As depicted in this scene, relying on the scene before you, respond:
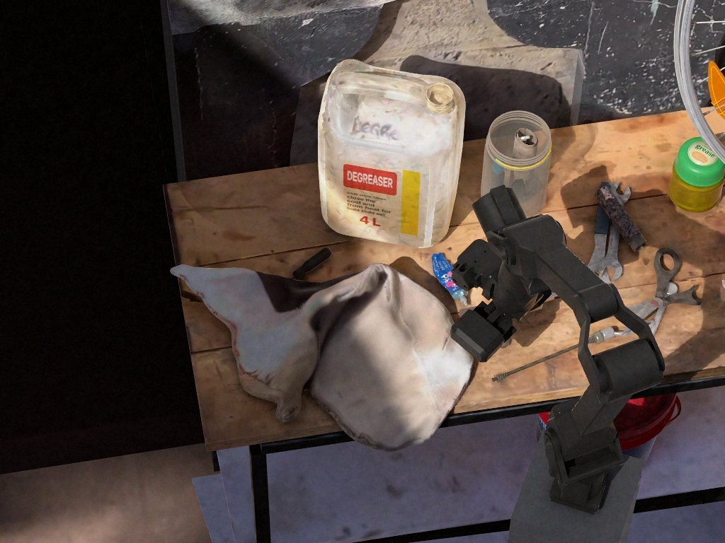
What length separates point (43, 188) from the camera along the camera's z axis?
4232 mm

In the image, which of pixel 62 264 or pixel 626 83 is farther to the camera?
pixel 62 264

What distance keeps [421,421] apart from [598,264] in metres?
0.350

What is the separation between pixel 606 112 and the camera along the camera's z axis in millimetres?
3352

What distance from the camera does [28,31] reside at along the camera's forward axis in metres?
4.440

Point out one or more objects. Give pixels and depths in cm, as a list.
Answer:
- scissors [648, 305]: 306.3 cm
- mottled dark cylinder [625, 229]: 312.8 cm
- small jar [692, 198]: 314.5 cm
- silver bicycle wheel [685, 25]: 295.8 cm
- white jerry can [373, 162]: 298.1 cm
- black handle [322, 252]: 311.2 cm

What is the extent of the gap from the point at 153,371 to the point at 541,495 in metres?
1.246

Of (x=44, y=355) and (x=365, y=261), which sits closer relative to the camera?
(x=365, y=261)

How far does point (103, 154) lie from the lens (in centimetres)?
427.6

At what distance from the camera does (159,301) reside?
4095mm

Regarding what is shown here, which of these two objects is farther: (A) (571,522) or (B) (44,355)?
(B) (44,355)

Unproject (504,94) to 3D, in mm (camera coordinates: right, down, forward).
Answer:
(209, -261, 3336)

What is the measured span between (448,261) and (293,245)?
8.51 inches

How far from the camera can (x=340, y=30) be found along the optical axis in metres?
3.097

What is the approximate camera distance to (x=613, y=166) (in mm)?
3219

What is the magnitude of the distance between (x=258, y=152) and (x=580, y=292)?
807 millimetres

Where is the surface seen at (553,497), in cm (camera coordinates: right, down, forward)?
(24.5, 29.0, 290.9)

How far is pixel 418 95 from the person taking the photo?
294.5 centimetres
